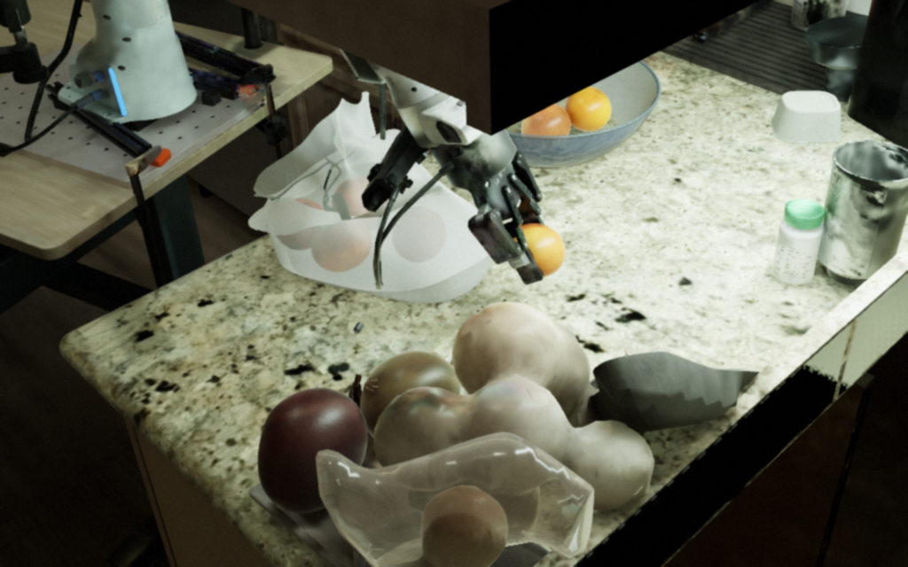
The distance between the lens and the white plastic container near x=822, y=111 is 1.374m.
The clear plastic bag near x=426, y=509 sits 0.691m from the camera.
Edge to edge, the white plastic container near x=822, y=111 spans 0.089m.
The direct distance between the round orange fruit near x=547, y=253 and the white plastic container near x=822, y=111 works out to 0.568m.
